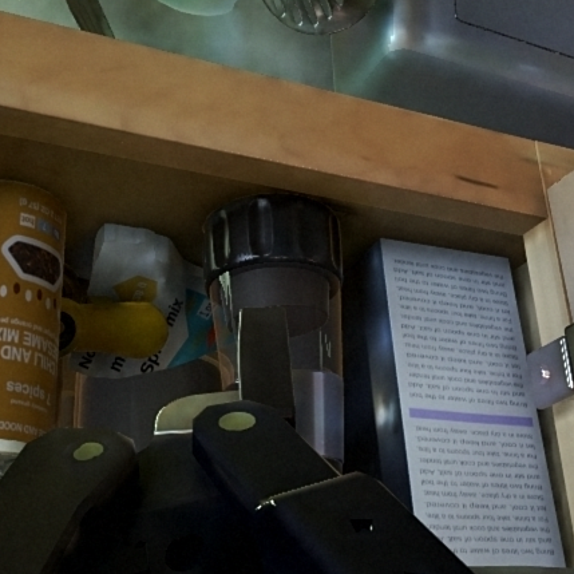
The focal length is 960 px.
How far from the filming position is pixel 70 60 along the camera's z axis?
1.147 feet

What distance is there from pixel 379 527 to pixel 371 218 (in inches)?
13.25

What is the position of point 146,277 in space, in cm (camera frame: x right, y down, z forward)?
(-6.3, -0.4, 42.6)

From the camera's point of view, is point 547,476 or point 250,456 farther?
point 547,476

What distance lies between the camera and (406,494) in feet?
1.29

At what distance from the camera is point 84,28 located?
0.71m

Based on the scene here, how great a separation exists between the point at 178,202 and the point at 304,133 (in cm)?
6.2

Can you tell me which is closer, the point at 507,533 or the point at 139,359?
the point at 507,533

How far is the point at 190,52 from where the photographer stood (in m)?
0.79

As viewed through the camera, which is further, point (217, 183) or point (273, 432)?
point (217, 183)

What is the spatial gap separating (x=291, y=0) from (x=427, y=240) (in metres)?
0.49

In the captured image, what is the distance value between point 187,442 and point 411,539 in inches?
1.69

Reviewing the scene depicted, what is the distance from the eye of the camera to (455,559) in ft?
0.29

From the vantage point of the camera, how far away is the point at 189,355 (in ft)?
1.57

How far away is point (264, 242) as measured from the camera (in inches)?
15.22

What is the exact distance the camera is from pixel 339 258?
15.91 inches

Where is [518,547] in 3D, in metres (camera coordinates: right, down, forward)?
(0.096, 0.108, 0.396)
